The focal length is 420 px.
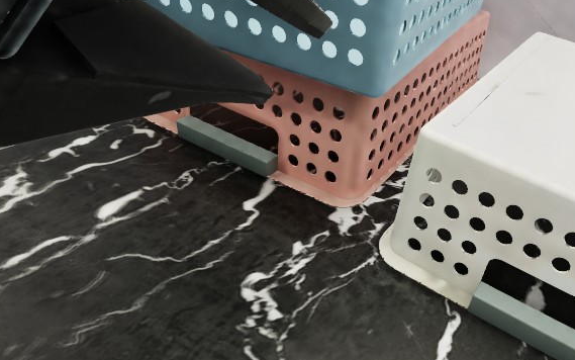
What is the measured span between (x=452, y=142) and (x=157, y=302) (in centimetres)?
15.7

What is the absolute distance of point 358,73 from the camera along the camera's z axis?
21.1 cm

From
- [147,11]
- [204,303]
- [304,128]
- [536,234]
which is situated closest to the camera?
[147,11]

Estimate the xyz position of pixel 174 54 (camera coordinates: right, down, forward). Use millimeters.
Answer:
(-28, -37, 134)

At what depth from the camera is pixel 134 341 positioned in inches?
8.46

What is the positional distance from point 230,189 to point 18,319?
0.111m

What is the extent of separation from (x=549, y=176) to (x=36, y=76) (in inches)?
6.90

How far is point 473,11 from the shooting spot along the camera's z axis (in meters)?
0.350

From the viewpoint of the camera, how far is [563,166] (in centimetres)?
16.8

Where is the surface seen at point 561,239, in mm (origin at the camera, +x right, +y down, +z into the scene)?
(124, 28, 163)

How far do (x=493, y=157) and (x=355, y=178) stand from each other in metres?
0.106

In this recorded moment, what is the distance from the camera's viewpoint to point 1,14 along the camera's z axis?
0.088 metres

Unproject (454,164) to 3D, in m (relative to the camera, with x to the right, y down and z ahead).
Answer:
(0.082, -0.008, 0.188)

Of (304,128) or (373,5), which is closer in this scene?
(373,5)

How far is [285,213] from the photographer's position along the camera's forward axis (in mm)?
273

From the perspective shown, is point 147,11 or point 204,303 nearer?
point 147,11

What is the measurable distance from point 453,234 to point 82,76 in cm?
16.8

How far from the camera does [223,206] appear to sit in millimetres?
281

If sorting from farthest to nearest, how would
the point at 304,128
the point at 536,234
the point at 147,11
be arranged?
the point at 304,128 → the point at 536,234 → the point at 147,11

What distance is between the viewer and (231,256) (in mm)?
249

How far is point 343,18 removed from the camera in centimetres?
19.8

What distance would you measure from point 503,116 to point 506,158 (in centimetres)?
4.4
